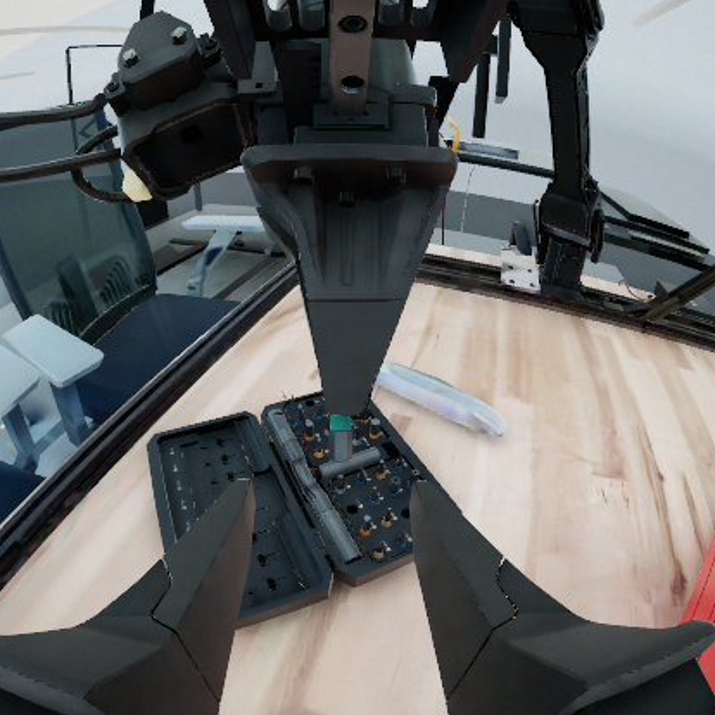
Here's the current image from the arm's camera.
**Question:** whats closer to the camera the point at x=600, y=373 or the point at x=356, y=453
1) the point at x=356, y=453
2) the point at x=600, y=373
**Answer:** 1

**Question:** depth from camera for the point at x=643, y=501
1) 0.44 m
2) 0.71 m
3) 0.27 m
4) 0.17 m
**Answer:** 3

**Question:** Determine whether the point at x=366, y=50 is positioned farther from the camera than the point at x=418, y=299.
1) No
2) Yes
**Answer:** 1

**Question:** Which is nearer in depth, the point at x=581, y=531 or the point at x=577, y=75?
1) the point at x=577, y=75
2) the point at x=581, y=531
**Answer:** 2

